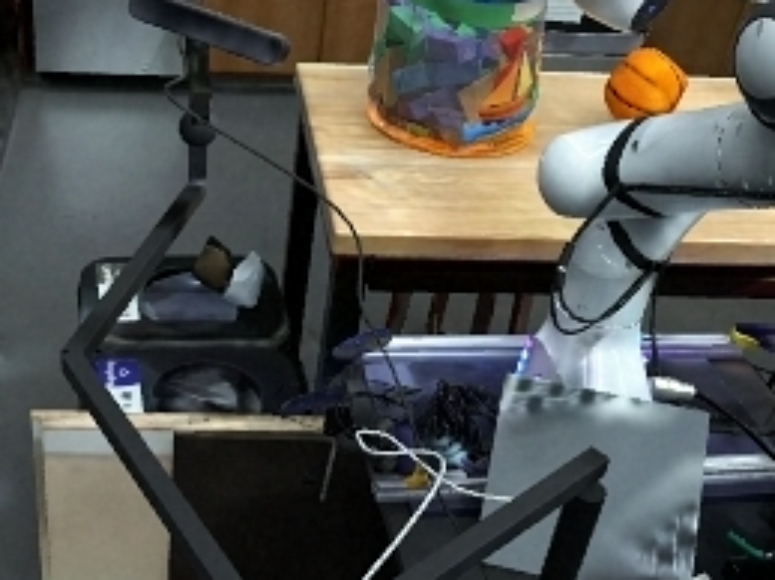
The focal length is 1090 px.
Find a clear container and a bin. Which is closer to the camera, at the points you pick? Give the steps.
Clear container: at (429, 25), depth: about 167.3 cm
Bin: at (193, 300), depth: about 215.2 cm
Comparison: 167.3 < 215.2
Answer: clear container
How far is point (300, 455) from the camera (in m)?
1.781
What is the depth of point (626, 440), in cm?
125.9
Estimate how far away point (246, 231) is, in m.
3.410
